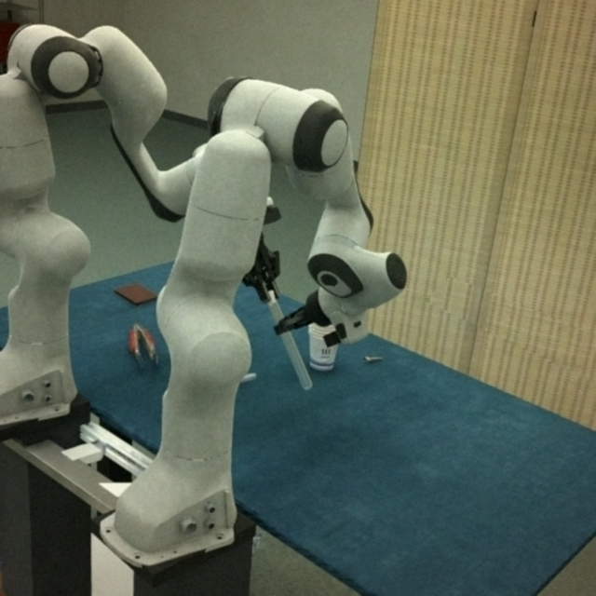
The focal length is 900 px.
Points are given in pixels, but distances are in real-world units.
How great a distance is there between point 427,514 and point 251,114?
75.6cm

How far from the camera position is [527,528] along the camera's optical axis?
1545mm

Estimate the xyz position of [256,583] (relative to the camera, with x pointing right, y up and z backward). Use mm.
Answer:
(-114, -783, -2464)

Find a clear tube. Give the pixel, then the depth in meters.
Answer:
(291, 346), 1.859 meters

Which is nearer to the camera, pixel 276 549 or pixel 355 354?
pixel 355 354

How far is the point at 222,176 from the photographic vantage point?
1224mm

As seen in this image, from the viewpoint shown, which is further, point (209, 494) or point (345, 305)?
point (345, 305)

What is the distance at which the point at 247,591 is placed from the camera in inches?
60.13

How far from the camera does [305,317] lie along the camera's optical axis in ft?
5.796

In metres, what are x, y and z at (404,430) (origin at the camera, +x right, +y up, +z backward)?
(0.216, -0.269, -1.821)

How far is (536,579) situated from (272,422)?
61.1 centimetres

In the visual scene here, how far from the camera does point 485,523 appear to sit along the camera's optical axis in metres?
1.548

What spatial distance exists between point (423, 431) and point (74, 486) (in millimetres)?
691

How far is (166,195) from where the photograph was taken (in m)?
1.788

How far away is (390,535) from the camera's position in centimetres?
149.7

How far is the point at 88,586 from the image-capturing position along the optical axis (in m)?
1.969

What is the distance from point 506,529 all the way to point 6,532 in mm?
1038

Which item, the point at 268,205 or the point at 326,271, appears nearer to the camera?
the point at 326,271
